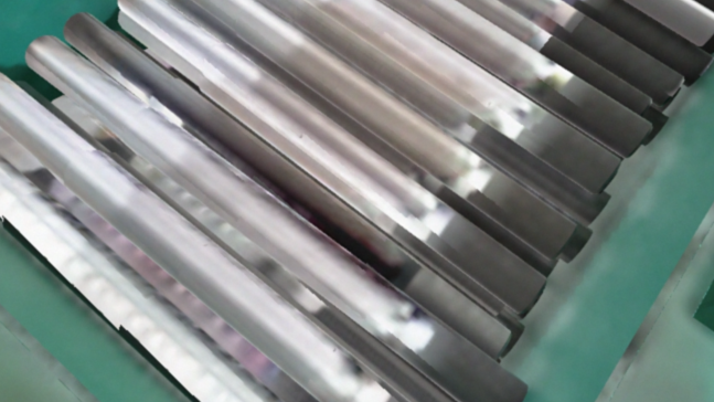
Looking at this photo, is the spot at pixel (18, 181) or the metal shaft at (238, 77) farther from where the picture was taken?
The metal shaft at (238, 77).
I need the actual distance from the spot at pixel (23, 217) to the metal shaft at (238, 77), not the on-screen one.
Approx. 59 millimeters.
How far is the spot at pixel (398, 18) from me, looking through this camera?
Approx. 148 millimeters.
